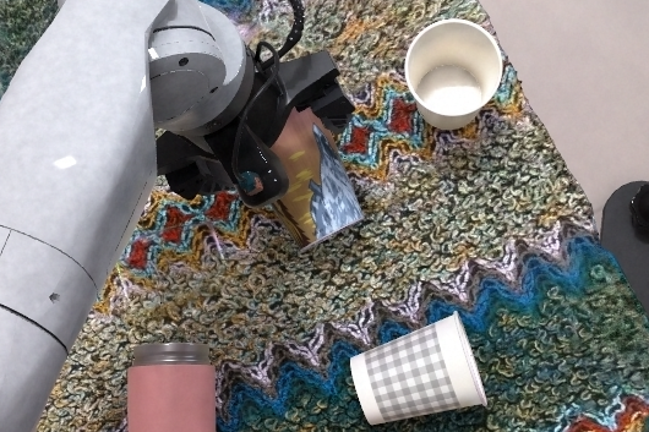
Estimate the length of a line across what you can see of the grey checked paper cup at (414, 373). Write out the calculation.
True size ≈ 6.0 cm
Edges: (402, 336), (428, 414)
Apparent size = √((428 - 402)² + (414 - 336)²) = 82 px
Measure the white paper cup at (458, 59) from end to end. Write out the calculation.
True size ≈ 8.1 cm
Edges: (417, 108), (485, 30)
Apparent size = √((485 - 417)² + (108 - 30)²) = 103 px
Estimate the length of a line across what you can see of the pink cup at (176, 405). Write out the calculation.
True size ≈ 6.6 cm
Edges: (127, 405), (215, 405)
Apparent size = 215 - 127 = 88 px
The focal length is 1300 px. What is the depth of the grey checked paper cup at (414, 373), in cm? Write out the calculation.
Depth = focal length · true size / apparent size = 1300 · 6.0 / 82 = 95.1 cm
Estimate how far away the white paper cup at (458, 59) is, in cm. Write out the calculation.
Depth = focal length · true size / apparent size = 1300 · 8.1 / 103 = 102.2 cm
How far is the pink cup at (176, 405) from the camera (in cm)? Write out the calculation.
Depth = focal length · true size / apparent size = 1300 · 6.6 / 88 = 97.5 cm
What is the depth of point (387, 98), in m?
1.054
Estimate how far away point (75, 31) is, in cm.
68.0
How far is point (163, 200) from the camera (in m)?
1.053
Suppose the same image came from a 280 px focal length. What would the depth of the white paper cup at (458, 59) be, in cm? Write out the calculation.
Depth = focal length · true size / apparent size = 280 · 8.1 / 103 = 22.0 cm
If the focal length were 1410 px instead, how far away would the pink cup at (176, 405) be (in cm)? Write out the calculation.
Depth = focal length · true size / apparent size = 1410 · 6.6 / 88 = 105.8 cm
